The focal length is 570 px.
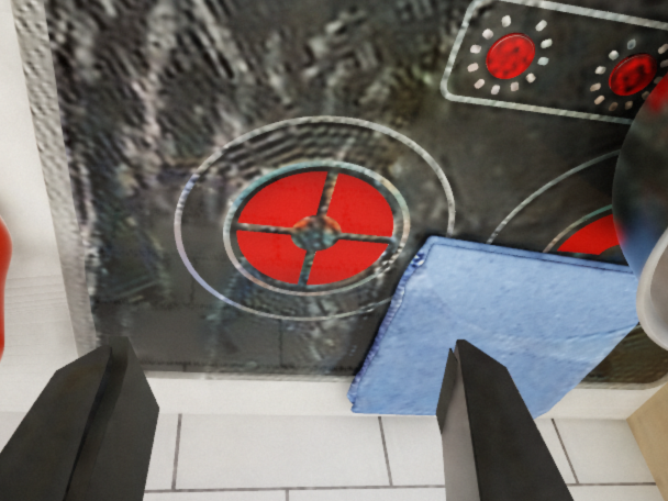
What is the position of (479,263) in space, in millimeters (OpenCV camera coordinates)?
(51, 4, 199)

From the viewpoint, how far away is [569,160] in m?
0.176

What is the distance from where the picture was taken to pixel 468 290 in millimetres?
209

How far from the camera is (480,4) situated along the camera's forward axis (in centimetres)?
13.8

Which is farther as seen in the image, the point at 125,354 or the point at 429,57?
the point at 429,57

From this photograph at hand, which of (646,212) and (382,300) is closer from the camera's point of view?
(646,212)

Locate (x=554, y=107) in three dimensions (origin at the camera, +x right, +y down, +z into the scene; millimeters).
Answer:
(62, -40, 161)

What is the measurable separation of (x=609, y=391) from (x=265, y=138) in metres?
0.235

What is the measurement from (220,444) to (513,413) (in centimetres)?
20.2

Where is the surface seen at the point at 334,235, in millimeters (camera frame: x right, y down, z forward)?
(0, -5, 189)

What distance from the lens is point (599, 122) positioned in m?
0.167

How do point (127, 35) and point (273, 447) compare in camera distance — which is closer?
point (127, 35)

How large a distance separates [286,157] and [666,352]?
20.8cm

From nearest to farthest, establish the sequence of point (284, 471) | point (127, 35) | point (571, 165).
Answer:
point (127, 35) < point (571, 165) < point (284, 471)

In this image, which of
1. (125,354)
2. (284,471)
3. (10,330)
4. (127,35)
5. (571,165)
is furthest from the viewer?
(284,471)

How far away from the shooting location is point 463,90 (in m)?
0.154

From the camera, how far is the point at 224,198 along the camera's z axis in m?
0.173

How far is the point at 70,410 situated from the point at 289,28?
9.7 centimetres

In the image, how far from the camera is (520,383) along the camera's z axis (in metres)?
0.263

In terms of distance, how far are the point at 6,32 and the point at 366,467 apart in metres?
0.225

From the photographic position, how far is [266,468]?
260mm

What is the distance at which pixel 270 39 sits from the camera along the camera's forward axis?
0.455 ft

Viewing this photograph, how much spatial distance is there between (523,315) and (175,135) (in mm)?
147
